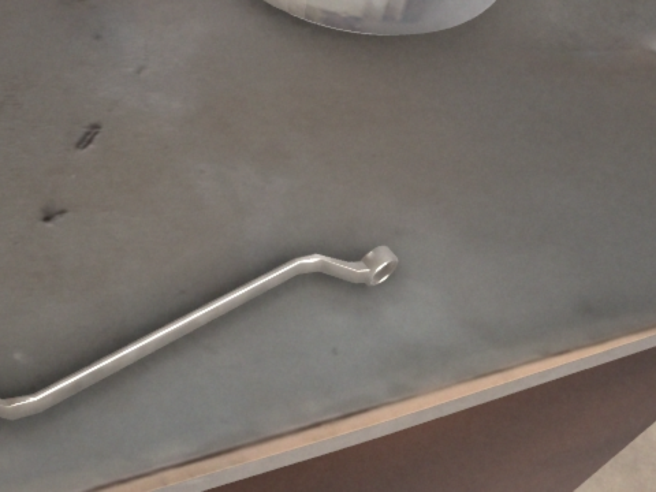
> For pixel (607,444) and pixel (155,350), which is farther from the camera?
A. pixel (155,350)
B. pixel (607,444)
B. pixel (607,444)
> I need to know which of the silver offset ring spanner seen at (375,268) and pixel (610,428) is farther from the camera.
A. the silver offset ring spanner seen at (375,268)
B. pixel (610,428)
B. pixel (610,428)
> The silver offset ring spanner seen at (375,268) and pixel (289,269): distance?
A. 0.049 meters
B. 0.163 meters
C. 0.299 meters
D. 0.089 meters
A. 0.049 meters
